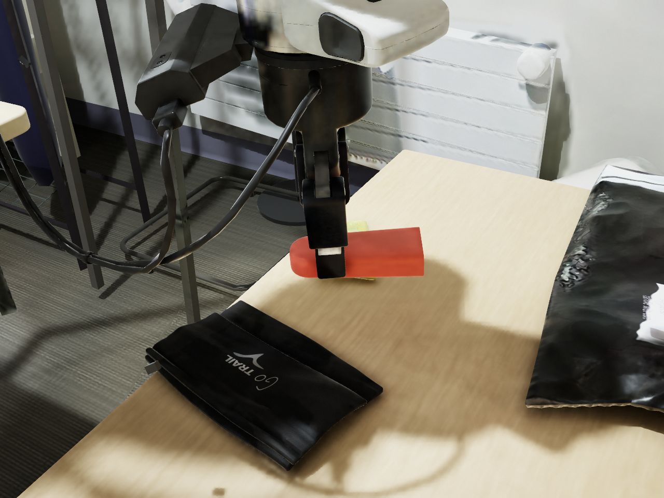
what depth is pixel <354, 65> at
Its depth is about 0.436 m.
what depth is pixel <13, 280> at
Its depth is about 1.985 m.
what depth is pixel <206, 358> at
Its depth is about 0.552 m.
